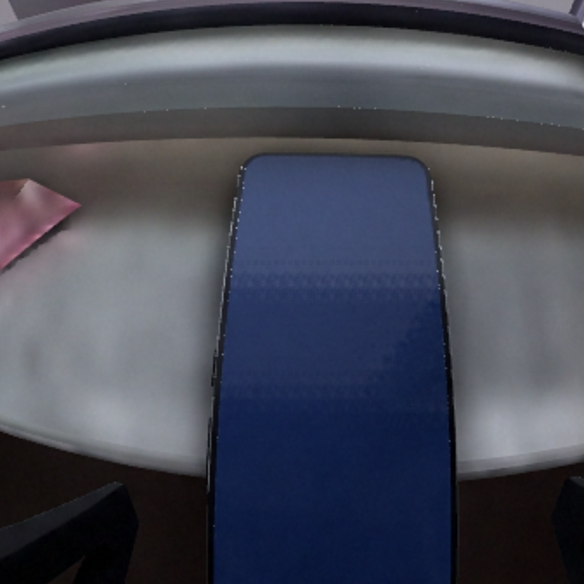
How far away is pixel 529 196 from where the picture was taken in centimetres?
15.4

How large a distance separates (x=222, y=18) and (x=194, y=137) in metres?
0.054

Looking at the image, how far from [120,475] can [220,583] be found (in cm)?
21.6

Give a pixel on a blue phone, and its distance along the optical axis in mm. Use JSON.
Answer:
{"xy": [317, 269], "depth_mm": 139}

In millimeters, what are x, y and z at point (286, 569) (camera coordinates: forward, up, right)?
(106, -82, -3)

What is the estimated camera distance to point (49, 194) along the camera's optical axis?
161mm

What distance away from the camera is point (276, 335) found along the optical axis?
0.433ft

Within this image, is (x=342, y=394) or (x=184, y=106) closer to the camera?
(x=342, y=394)

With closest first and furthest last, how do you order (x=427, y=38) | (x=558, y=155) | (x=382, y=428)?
(x=382, y=428)
(x=427, y=38)
(x=558, y=155)

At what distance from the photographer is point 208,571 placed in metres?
0.107

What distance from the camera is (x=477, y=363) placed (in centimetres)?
13.2

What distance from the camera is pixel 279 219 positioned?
14.7 centimetres

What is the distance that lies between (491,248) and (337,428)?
0.289 feet

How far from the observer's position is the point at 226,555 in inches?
4.27

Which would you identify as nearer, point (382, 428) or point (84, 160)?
point (382, 428)

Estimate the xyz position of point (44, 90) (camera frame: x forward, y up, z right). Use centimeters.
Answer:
(15.1, 8.4, -11.4)

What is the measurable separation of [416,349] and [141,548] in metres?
0.269

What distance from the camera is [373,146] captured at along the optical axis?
0.549 feet
